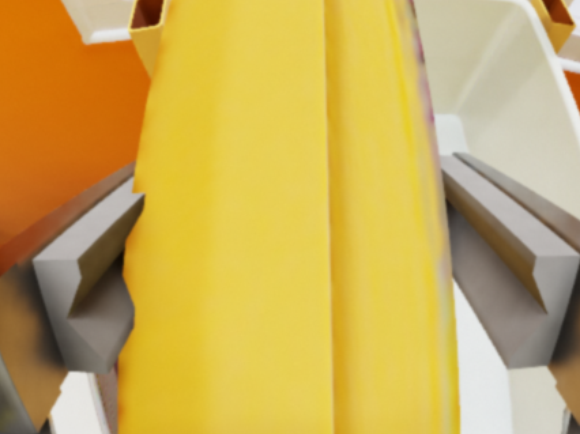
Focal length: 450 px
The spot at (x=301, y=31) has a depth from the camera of 9cm.
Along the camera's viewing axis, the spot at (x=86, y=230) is 6cm out.
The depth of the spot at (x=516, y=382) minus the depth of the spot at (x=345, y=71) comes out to 17cm.
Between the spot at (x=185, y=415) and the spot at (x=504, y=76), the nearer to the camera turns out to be the spot at (x=185, y=415).
